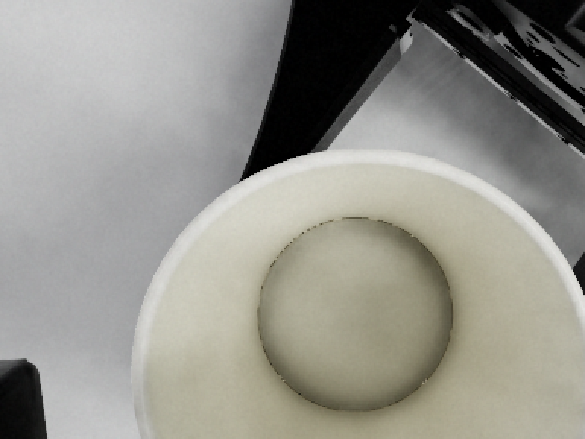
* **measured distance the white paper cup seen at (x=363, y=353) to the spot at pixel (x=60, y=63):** 11.1 centimetres
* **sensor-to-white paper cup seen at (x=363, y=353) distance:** 20.7 centimetres
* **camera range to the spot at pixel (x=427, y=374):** 20.7 centimetres
